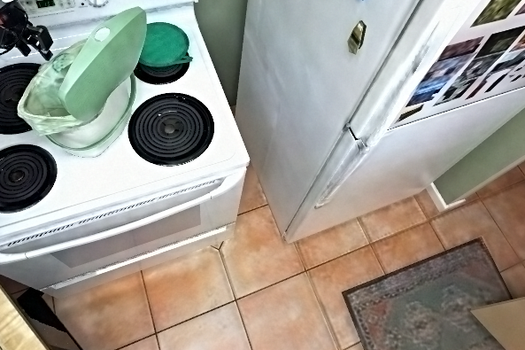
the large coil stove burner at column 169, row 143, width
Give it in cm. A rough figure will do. 19
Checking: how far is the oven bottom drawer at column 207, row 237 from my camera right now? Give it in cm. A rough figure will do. 174
